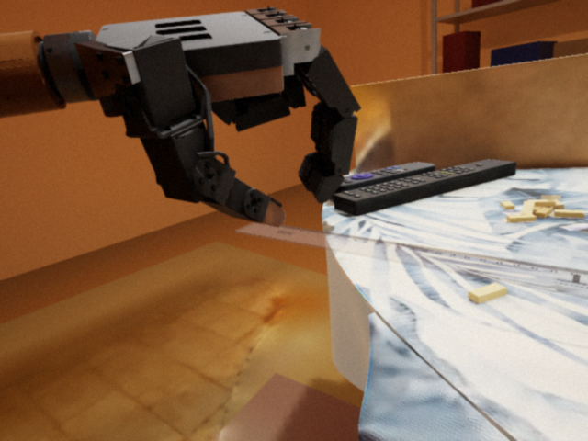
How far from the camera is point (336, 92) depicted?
27.2cm

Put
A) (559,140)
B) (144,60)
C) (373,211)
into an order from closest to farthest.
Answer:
(144,60), (373,211), (559,140)

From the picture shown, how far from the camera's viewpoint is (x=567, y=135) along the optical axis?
16.84 inches

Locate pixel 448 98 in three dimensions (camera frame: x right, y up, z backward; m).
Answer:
(0.196, 0.154, -0.470)

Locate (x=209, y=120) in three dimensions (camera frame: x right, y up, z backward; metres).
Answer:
(-0.049, 0.058, -0.215)

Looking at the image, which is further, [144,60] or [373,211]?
[373,211]

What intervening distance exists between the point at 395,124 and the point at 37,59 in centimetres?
40.8

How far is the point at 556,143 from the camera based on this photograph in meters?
0.435

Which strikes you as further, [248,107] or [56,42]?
[248,107]

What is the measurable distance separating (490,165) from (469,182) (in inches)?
1.78

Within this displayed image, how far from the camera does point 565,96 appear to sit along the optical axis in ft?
1.369

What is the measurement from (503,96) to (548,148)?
3.20 inches

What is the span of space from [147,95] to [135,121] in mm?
19

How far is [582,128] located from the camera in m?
0.420

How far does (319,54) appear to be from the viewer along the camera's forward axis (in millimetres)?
254

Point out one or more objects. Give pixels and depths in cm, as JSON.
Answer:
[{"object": "clear plastic ruler", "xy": [480, 265], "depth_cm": 22.6}, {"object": "long black remote control", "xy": [457, 181], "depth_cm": 39.6}]

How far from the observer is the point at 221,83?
0.238 metres

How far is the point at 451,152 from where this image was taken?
489 mm
